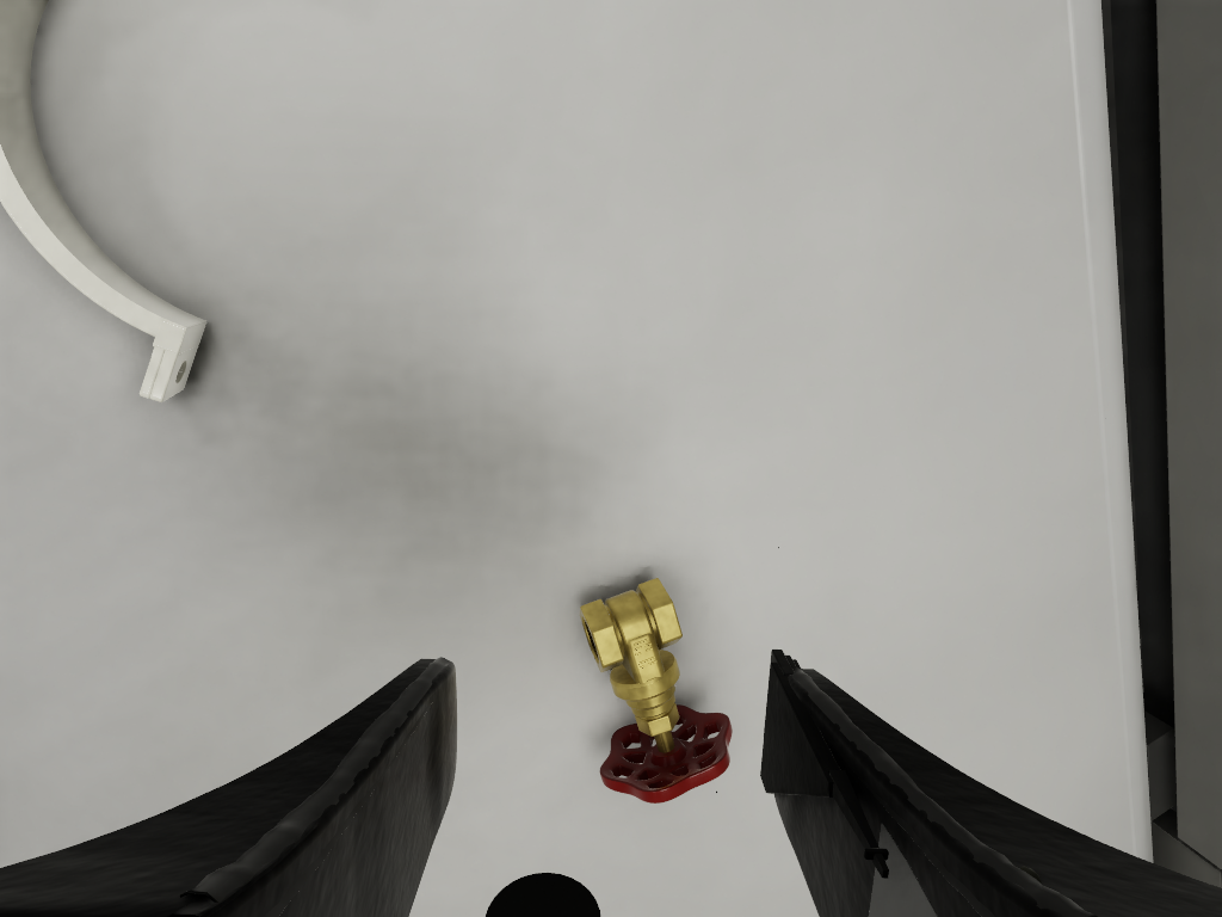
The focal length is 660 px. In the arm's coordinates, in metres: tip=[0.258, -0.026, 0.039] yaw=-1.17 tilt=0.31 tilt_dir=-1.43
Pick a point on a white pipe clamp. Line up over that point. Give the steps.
White pipe clamp: pixel (36, 186)
Going straight down, the gripper lands at: (507, 486)
Error right in the picture ≈ -0.114 m
Error up in the picture ≈ 0.087 m
Picture right, in the arm's axes = (cos(yaw), sin(yaw)) = (cos(-1.17), sin(-1.17)) = (0.390, -0.921)
Picture up, in the arm's axes = (-sin(yaw), cos(yaw)) = (0.921, 0.390)
Move = error right × picture right + error up × picture up = -0.114 × (0.390, -0.921) + 0.087 × (0.921, 0.390) = (0.036, 0.139) m
Goal = tip + move = (0.258, -0.026) + (0.036, 0.139) = (0.294, 0.113) m
Length of the move = √(0.036² + 0.139²) = 0.144 m
Lined up before the move (within 0.02 m)? 0.144 ≥ 0.02, so no
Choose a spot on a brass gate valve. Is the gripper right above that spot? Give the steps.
Brass gate valve: pixel (673, 762)
Going straight down, the gripper lands at: (507, 486)
Error right in the picture ≈ 0.056 m
Error up in the picture ≈ -0.100 m
Picture right, in the arm's axes = (cos(yaw), sin(yaw)) = (cos(-1.17), sin(-1.17)) = (0.390, -0.921)
Picture up, in the arm's axes = (-sin(yaw), cos(yaw)) = (0.921, 0.390)
Move = error right × picture right + error up × picture up = 0.056 × (0.390, -0.921) + (-0.100) × (0.921, 0.390) = (-0.070, -0.091) m
Goal = tip + move = (0.258, -0.026) + (-0.070, -0.091) = (0.188, -0.117) m
Length of the move = √((-0.070)² + (-0.091)²) = 0.115 m
Lined up (within 0.02 m)? 0.115 ≥ 0.02, so no
